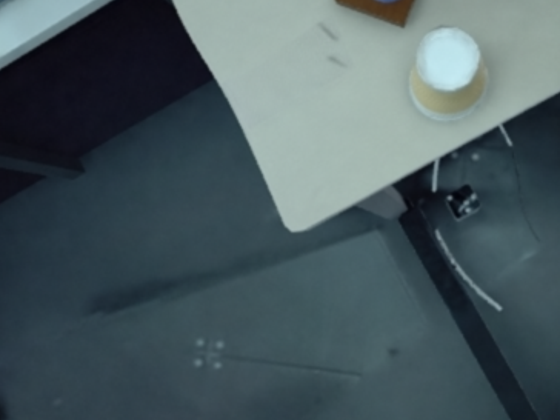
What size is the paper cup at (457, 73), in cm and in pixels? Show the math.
Actual span ≈ 7.2 cm
Endpoints: (410, 73), (489, 73)
Span in pixels = 489 - 410 = 79 px
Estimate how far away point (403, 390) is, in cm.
140.1
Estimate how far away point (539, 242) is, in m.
1.373
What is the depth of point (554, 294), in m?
1.372
